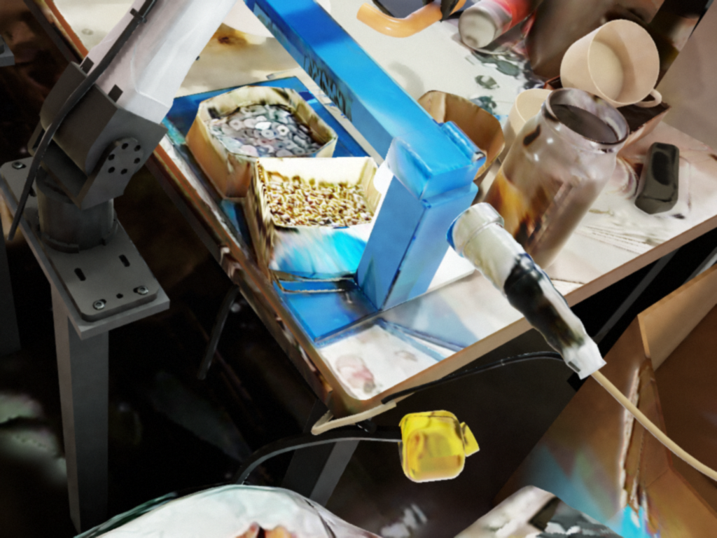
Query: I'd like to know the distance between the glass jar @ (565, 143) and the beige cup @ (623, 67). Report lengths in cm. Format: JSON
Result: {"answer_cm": 40.9}
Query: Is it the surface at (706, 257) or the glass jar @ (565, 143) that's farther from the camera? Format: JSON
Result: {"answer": "surface at (706, 257)"}
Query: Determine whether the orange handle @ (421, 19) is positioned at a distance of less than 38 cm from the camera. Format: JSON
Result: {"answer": false}
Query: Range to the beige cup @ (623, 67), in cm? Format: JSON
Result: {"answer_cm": 100.5}
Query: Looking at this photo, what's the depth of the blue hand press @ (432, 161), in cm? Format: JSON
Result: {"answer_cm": 57.9}
